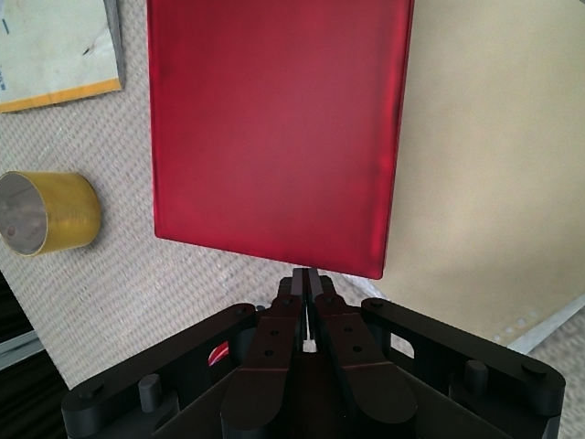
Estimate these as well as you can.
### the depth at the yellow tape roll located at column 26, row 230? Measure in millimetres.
Approximately 324 mm

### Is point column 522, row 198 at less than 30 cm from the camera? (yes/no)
Yes

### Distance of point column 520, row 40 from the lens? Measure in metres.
Approximately 0.164 m

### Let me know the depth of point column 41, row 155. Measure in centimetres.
Approximately 34.6 cm

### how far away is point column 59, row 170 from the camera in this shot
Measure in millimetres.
Approximately 339 mm

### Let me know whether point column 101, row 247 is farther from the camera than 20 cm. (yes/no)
Yes

